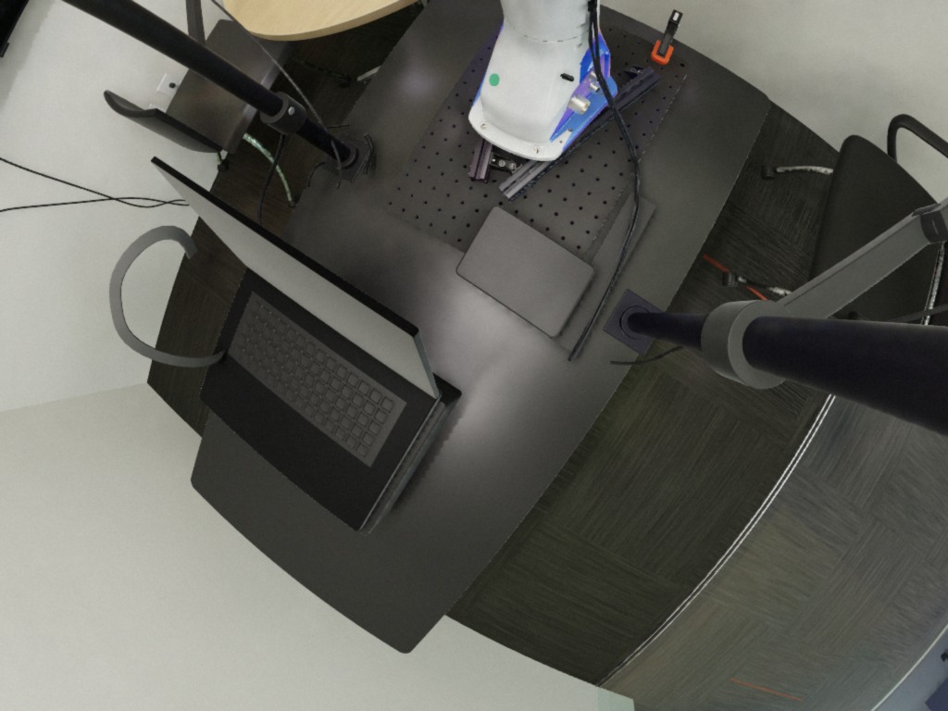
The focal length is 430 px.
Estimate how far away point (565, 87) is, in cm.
43.3
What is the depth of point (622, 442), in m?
1.28
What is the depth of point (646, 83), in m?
0.50
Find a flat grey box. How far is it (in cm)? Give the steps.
Pixel: (541, 268)
Endpoints: (474, 237), (575, 304)
Span in pixels = √((575 - 474)² + (304 - 237)²) = 121 px
Actual span ≈ 16.2 cm
Depth = focal length × actual span / span in pixels = 430 × 16.2 / 121 = 57.6 cm
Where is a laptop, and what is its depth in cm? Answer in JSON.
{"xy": [326, 417], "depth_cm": 56.4}
